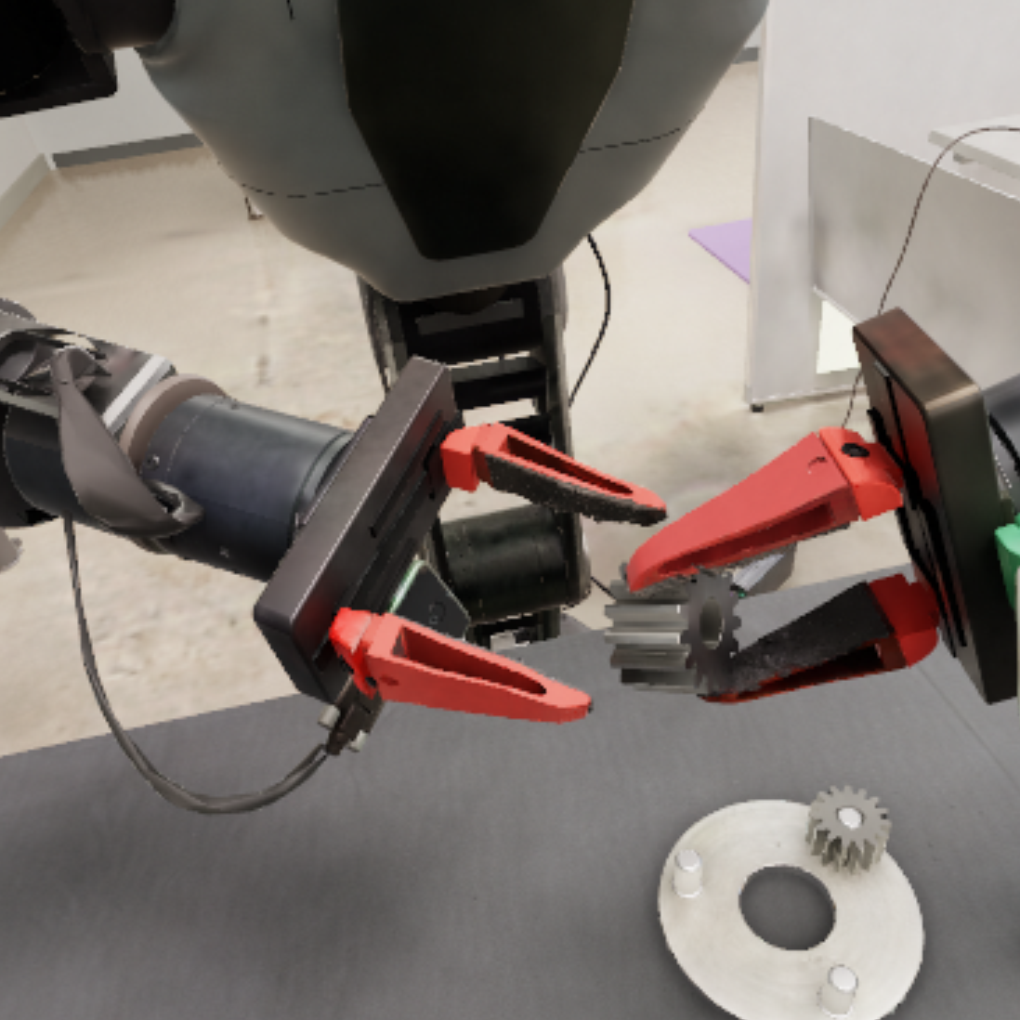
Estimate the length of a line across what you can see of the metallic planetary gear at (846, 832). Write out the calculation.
Physical size ≈ 4.4 cm
Opposite edges: (836, 872), (856, 794)
Size in the image = √((856 - 836)² + (872 - 794)²) = 81 px
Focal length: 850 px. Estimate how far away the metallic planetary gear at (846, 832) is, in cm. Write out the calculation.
Depth = focal length · physical size / size in the image = 850 · 4.4 / 81 = 46.2 cm
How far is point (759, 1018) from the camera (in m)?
0.421
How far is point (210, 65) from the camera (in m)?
0.431
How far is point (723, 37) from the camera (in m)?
0.484
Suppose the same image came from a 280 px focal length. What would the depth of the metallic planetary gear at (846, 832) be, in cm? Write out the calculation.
Depth = focal length · physical size / size in the image = 280 · 4.4 / 81 = 15.2 cm
